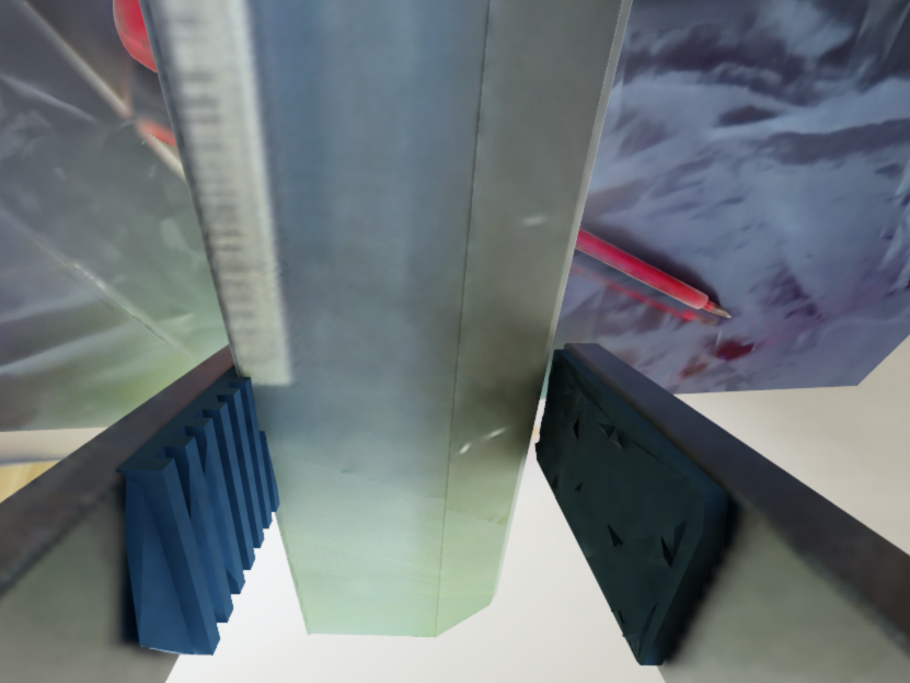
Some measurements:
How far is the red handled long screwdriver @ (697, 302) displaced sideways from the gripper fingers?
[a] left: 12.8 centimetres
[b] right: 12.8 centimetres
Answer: b
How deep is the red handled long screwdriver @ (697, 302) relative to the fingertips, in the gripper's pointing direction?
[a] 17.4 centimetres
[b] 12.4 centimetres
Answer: b
